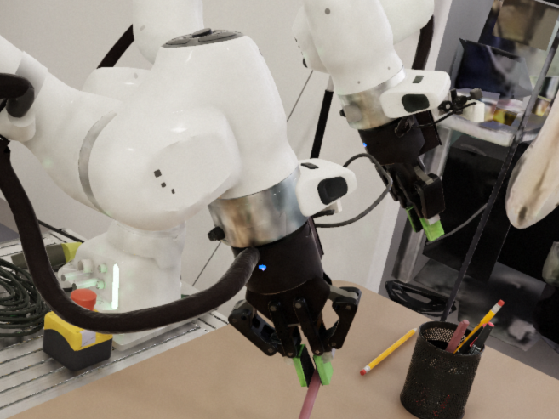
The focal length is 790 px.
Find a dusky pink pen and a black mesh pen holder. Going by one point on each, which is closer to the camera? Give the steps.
Dusky pink pen: at (311, 399), depth: about 76.2 cm
Black mesh pen holder: at (422, 350), depth: about 95.7 cm
Comparison: 76.2 < 95.7
Closer: dusky pink pen
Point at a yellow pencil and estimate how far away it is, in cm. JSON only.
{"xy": [373, 363], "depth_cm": 106.4}
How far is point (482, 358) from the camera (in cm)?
115.1
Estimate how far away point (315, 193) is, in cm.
69.4
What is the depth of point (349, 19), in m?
0.891
